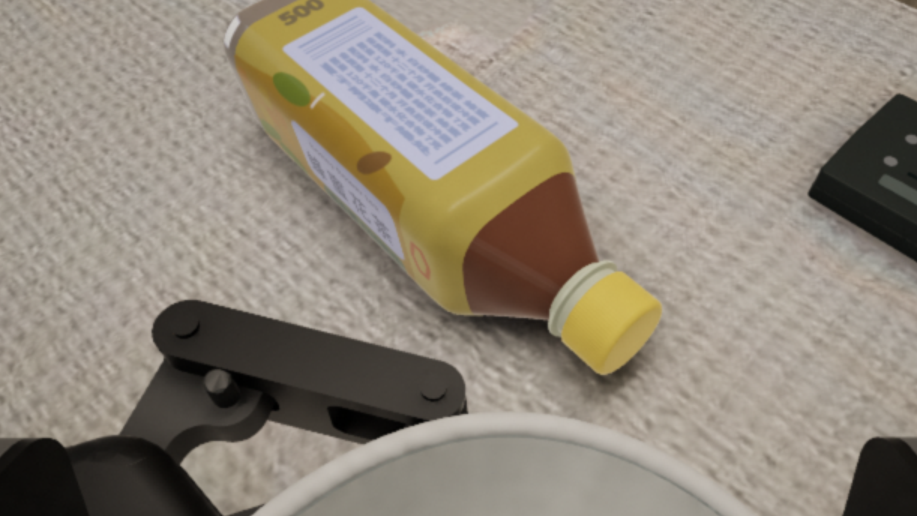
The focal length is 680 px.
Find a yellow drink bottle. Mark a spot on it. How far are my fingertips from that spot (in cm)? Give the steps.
Where the fingertips would meet: pixel (468, 465), depth ≈ 8.1 cm
Yellow drink bottle: pixel (502, 230), depth ≈ 21.6 cm
Forward = object depth − fingertip depth = 21.6 − 8.1 = 13.5 cm
Right of the fingertips ≈ 0.3 cm
Down from the fingertips ≈ -4.0 cm
Distance = √(forward² + right² + down²) = √(13.5² + 0.3² + (-4.0)²) = 14.1 cm
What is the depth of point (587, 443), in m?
0.076
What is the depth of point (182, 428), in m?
0.125
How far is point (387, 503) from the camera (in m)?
0.081
